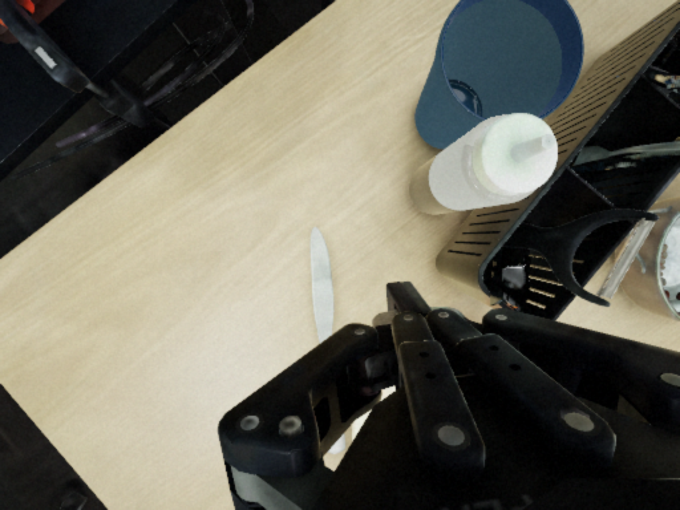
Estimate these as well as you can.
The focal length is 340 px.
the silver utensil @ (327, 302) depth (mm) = 330
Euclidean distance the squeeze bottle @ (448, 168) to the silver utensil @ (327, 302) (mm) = 173
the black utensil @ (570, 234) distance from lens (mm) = 230
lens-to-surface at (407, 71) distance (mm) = 318
